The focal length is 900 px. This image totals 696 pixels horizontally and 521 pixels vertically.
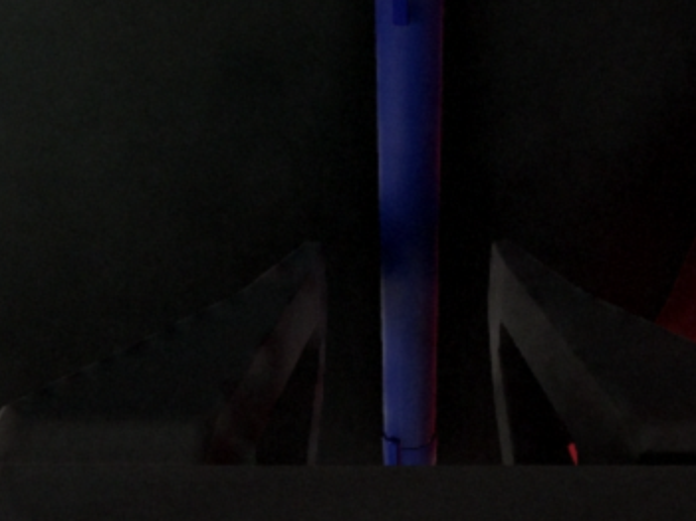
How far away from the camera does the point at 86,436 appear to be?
0.073 m

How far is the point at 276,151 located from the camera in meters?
0.147

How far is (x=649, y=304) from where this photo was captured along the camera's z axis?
16.2 cm

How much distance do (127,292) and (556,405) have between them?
91mm

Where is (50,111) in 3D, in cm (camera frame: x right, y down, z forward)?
(-4.7, -2.4, 14.5)

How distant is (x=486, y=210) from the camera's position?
0.152 metres

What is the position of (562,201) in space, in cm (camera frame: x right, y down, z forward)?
(3.6, -1.0, 15.1)

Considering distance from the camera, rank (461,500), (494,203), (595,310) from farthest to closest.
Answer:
(494,203) → (595,310) → (461,500)

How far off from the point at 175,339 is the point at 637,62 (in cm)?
8.4

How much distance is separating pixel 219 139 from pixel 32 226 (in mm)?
38

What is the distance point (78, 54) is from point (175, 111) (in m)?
0.017

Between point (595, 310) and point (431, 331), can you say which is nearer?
point (595, 310)

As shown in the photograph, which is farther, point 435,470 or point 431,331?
point 431,331

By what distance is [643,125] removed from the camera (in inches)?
5.59

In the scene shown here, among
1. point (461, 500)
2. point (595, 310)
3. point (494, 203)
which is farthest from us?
point (494, 203)

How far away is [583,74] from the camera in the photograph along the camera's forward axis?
13.8 cm

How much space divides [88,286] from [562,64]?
0.299 ft

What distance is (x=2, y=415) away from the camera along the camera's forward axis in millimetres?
77

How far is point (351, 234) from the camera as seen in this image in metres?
0.156

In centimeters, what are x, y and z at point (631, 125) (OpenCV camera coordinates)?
(4.6, -2.2, 14.2)

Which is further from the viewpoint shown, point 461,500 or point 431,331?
point 431,331

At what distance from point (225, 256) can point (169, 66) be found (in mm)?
36

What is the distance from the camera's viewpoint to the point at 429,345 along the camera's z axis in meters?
0.158
